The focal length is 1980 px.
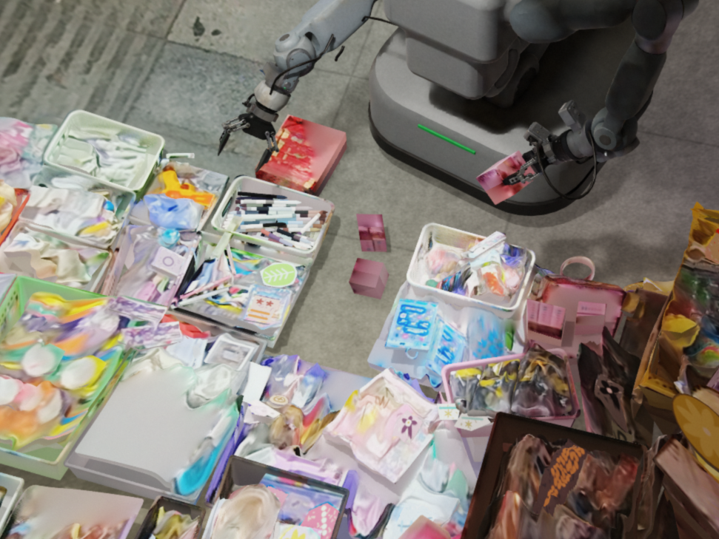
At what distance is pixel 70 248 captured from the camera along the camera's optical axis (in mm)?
4746

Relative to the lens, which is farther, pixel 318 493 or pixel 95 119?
pixel 95 119

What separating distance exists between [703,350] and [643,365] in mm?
149

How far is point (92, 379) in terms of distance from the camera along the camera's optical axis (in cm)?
442.2

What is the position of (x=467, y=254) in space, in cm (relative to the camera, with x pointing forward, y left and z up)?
(449.0, -24.5, 3.4)

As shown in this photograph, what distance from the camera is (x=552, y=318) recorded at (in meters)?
4.370

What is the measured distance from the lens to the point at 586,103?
4.658m

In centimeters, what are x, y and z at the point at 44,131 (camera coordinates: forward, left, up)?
(491.1, 78.1, 34.3)

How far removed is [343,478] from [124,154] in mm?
1101

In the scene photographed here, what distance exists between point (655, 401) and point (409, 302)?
0.624 metres

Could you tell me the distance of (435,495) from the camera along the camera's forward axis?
4.273m

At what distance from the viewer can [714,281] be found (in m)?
4.196

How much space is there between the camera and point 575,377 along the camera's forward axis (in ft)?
14.701

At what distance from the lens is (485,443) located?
170.89 inches

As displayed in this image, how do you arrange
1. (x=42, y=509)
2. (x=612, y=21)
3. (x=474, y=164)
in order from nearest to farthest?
(x=612, y=21) < (x=42, y=509) < (x=474, y=164)

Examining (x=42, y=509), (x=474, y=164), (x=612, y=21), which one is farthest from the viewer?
(x=474, y=164)

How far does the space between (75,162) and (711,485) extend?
6.142 ft

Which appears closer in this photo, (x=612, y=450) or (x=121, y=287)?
(x=612, y=450)

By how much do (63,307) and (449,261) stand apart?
897 mm

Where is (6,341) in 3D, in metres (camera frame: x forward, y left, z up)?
(4.534, 0.807, -0.166)

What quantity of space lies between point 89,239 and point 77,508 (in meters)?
0.733

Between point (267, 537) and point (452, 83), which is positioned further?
point (452, 83)

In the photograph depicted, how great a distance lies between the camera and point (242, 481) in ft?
14.125
